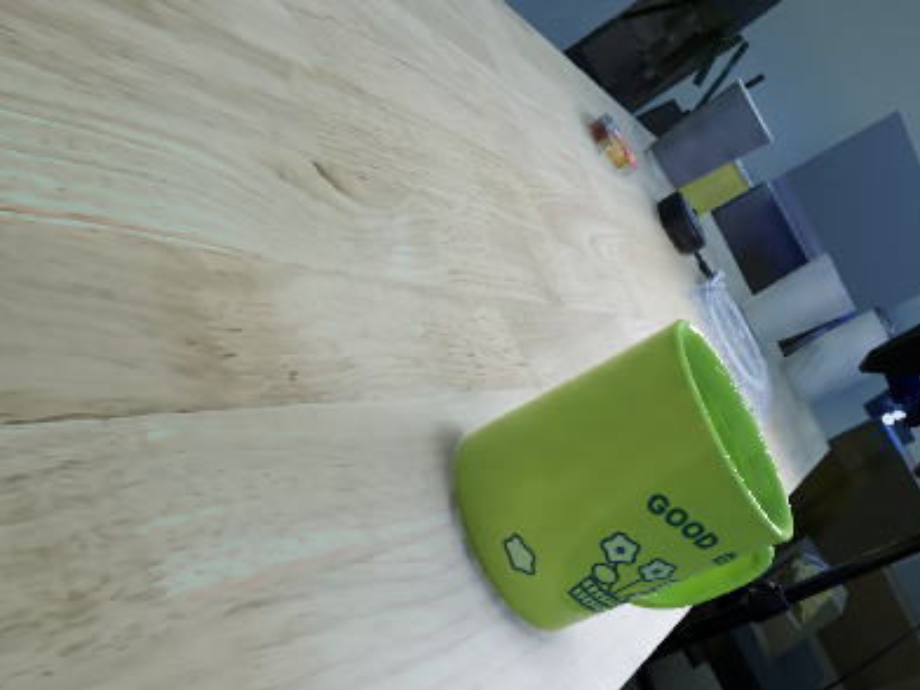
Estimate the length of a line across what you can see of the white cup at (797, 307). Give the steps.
Actual size ≈ 7.6 cm
Opposite edges: (784, 279), (809, 330)
Size in pixels = √((809 - 784)² + (330 - 279)²) = 57 px
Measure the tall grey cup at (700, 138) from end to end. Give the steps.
Actual size ≈ 13.5 cm
Opposite edges: (650, 166), (755, 110)
Size in pixels = √((755 - 650)² + (166 - 110)²) = 119 px
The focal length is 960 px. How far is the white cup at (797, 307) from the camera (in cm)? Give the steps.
Distance = focal length · actual size / size in pixels = 960 · 7.6 / 57 = 128.0 cm
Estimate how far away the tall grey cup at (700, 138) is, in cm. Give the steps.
Distance = focal length · actual size / size in pixels = 960 · 13.5 / 119 = 108.9 cm
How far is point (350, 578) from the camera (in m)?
0.273
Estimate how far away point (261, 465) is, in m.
0.261
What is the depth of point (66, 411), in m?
0.211
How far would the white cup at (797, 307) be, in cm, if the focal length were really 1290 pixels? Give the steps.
Distance = focal length · actual size / size in pixels = 1290 · 7.6 / 57 = 172.0 cm
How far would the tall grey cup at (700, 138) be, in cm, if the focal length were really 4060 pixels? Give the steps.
Distance = focal length · actual size / size in pixels = 4060 · 13.5 / 119 = 460.6 cm
